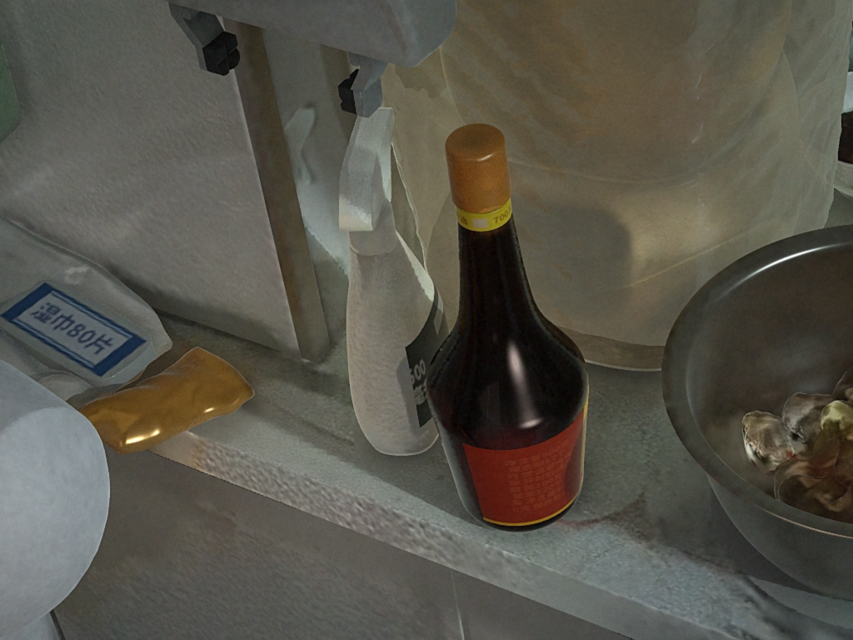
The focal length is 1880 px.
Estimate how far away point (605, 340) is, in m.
1.216
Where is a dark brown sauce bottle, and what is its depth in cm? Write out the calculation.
Pixel: (481, 394)
Edge pixels: (426, 390), (573, 341)
Size in pixels = sqrt((573 - 426)^2 + (390 - 341)^2) = 155 px
Actual size ≈ 9.1 cm
Distance = focal length * actual size / size in pixels = 1880 * 9.1 / 155 = 110.4 cm
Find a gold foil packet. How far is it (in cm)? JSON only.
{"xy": [139, 415], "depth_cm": 119.7}
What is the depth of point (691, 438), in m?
1.044
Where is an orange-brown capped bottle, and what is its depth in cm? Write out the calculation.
Pixel: (476, 194)
Edge pixels: (472, 123), (483, 212)
Size in pixels = sqrt((483 - 472)^2 + (212 - 123)^2) = 90 px
Actual size ≈ 4.8 cm
Distance = focal length * actual size / size in pixels = 1880 * 4.8 / 90 = 100.3 cm
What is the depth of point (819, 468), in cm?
112.2
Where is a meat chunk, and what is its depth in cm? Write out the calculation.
Pixel: (770, 447)
Edge pixels: (748, 458), (782, 420)
Size in pixels = sqrt((782 - 748)^2 + (458 - 420)^2) = 51 px
Actual size ≈ 3.1 cm
Distance = focal length * actual size / size in pixels = 1880 * 3.1 / 51 = 114.3 cm
